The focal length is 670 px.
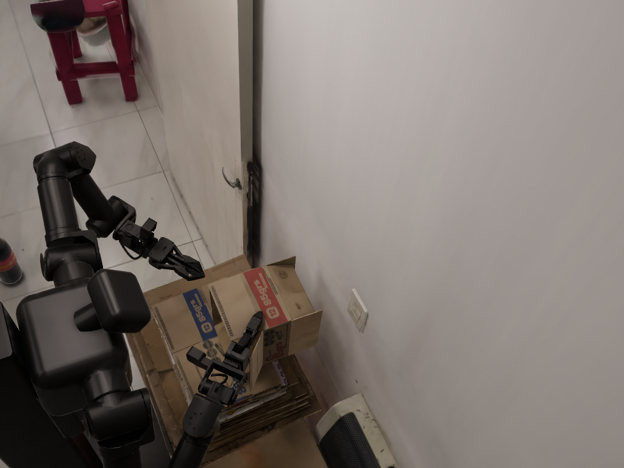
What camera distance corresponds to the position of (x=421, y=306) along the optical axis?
1.48 m

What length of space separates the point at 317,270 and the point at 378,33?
99.1 cm

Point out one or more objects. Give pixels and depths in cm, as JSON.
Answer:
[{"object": "flat cardboard box", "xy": [238, 412], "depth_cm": 211.5}, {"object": "white door", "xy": [220, 108], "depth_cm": 229.3}, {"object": "white light switch", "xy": [355, 310], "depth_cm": 187.2}]

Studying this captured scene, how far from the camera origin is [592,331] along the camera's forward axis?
3.162 ft

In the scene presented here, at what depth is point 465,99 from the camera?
1.07 m

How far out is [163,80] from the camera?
3.08 m

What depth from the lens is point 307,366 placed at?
262.2 cm

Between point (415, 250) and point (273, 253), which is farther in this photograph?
point (273, 253)

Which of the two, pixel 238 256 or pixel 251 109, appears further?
pixel 238 256

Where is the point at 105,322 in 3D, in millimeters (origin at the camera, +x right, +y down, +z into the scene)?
(-458, 197, 1479)

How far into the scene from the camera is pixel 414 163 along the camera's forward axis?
4.271 ft

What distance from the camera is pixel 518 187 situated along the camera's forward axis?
1.02m

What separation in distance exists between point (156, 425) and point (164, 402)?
0.49 metres

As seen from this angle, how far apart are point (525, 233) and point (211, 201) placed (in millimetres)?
2099

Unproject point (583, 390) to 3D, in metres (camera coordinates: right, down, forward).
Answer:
(0.418, 0.242, 1.026)

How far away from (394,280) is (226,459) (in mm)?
938

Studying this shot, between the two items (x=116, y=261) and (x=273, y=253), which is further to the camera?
(x=116, y=261)

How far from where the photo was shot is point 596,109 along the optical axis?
0.82 m
